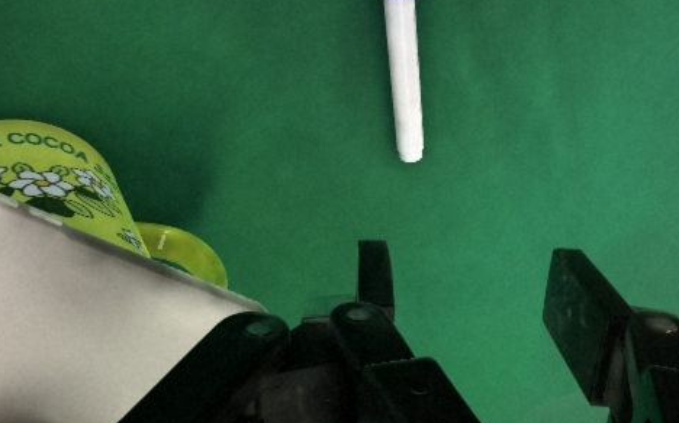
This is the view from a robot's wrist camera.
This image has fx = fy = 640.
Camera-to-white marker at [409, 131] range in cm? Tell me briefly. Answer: Estimated at 34.6 cm.
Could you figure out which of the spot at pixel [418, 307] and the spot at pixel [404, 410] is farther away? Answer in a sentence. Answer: The spot at pixel [418, 307] sits farther back.
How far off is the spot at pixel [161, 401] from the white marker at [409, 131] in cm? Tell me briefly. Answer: 26.8 cm
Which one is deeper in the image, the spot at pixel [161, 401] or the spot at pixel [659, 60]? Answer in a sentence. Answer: The spot at pixel [659, 60] is the more distant one.
